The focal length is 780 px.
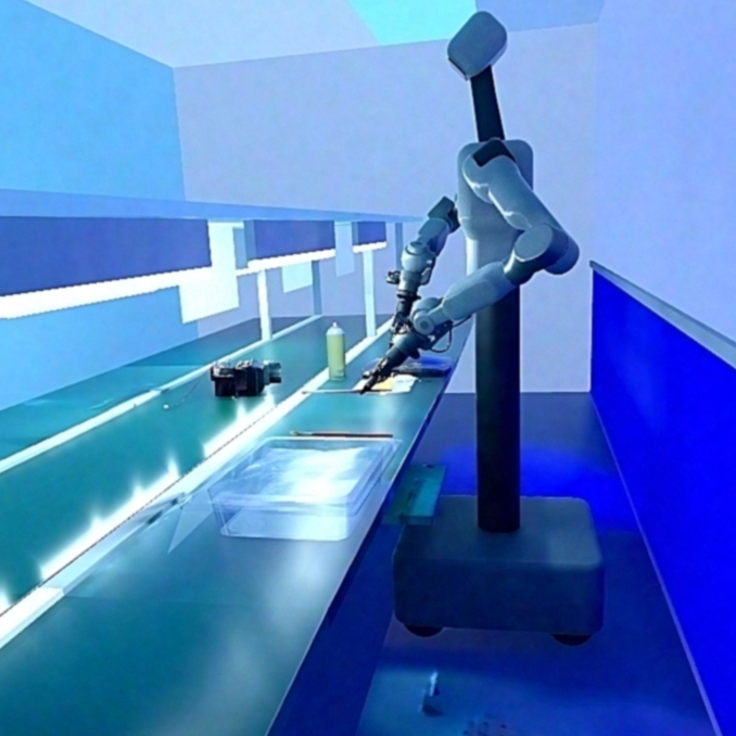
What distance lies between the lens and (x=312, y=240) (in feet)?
7.43

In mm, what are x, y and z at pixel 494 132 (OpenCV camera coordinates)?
(344, -637, 2166)

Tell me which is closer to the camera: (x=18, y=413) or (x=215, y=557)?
(x=215, y=557)

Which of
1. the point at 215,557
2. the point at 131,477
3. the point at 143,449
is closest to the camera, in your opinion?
the point at 215,557

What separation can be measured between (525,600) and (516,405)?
1.819 ft

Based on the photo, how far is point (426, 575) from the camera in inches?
84.98

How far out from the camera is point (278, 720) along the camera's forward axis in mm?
816

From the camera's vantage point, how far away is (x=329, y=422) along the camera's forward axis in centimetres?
210.4

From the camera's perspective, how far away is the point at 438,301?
196.8 centimetres

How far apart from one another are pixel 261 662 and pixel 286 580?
0.23 metres

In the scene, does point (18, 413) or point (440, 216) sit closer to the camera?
point (18, 413)

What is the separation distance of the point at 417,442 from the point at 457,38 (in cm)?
109.0

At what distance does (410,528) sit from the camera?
2.40m

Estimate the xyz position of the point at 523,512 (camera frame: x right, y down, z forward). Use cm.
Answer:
(50.0, 46.7, 248.5)

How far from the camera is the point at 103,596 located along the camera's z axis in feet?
3.64

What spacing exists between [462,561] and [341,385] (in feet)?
2.48

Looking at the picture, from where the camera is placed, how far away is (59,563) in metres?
1.24
